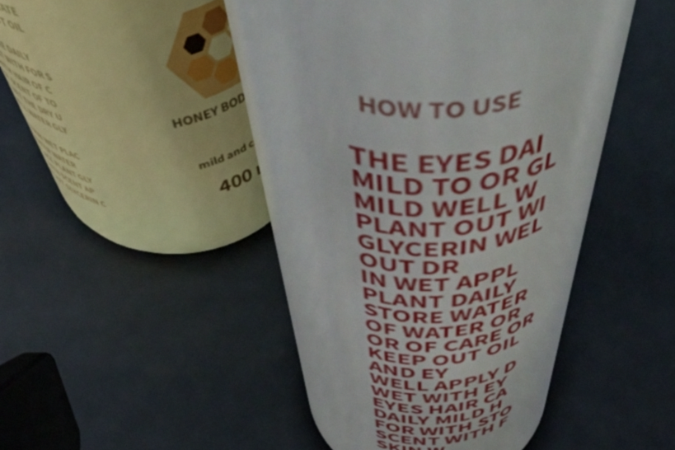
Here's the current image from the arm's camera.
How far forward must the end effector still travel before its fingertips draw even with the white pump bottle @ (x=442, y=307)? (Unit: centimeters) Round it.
4 cm
